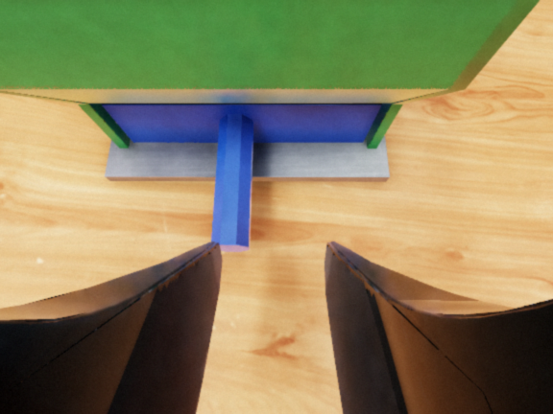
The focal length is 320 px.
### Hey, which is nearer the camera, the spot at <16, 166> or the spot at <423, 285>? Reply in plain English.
Checking the spot at <16, 166> against the spot at <423, 285>, the one with less depth is the spot at <423, 285>.

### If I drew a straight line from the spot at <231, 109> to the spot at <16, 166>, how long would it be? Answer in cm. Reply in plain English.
The 3D distance between the spot at <231, 109> and the spot at <16, 166> comes to 15.0 cm.

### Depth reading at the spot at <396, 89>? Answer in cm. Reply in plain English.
The depth of the spot at <396, 89> is 10.4 cm.

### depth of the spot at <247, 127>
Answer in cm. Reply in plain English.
The spot at <247, 127> has a depth from the camera of 17.0 cm.

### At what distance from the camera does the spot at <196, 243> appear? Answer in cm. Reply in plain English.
The depth of the spot at <196, 243> is 18.8 cm.

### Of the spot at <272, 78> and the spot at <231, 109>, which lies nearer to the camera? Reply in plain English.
The nearer to the camera, of the spot at <272, 78> and the spot at <231, 109>, is the spot at <272, 78>.

